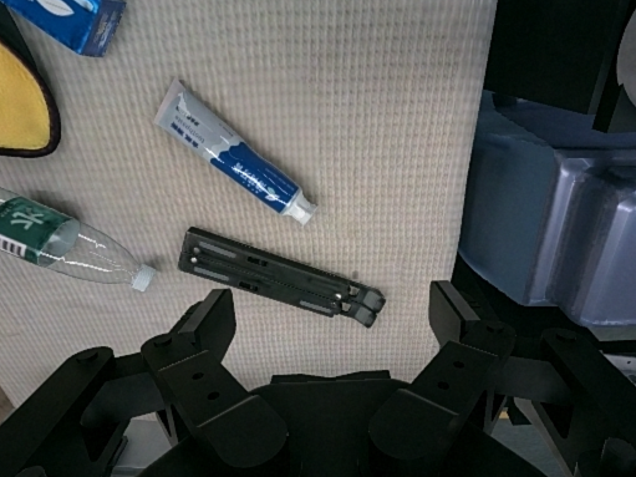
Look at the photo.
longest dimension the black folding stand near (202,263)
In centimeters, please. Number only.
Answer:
27.3
